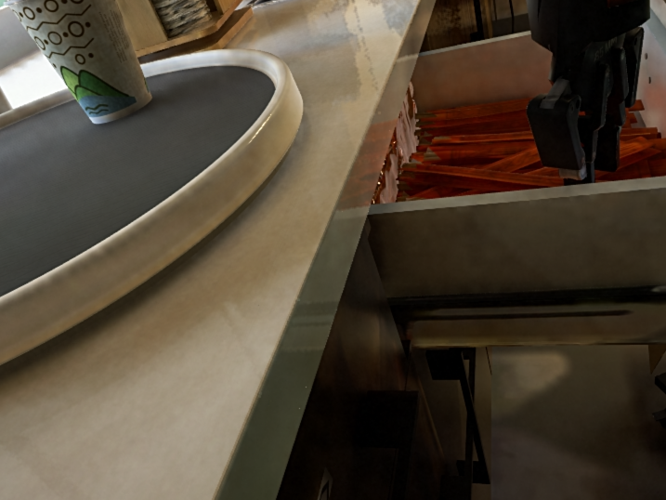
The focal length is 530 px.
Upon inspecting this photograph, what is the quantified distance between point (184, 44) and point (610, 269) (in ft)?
2.067

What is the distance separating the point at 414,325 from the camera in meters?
0.457

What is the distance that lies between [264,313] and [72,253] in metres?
0.125

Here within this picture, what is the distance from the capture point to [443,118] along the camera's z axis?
65.3cm

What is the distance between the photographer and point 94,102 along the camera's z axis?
471mm

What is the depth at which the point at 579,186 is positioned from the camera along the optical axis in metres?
0.359

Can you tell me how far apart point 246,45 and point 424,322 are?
0.443 metres

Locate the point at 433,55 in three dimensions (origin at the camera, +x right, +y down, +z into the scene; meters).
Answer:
(0.123, -0.238, 0.644)

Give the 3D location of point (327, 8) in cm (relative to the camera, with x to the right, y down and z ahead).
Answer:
(-0.7, -32.7, 71.8)

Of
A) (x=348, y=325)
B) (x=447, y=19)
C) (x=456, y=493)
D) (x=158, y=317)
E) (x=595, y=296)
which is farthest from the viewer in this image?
(x=447, y=19)

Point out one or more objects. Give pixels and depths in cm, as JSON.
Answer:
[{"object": "white paper cup", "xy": [77, 52], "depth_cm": 44.1}]

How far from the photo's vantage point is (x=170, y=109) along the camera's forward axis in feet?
1.515

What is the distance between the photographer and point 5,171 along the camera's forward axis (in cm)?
45.3

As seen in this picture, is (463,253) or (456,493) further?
(456,493)

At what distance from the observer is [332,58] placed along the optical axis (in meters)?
0.527

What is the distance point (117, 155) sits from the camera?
402 millimetres

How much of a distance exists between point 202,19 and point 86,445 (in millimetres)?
629

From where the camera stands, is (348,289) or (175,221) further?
(348,289)
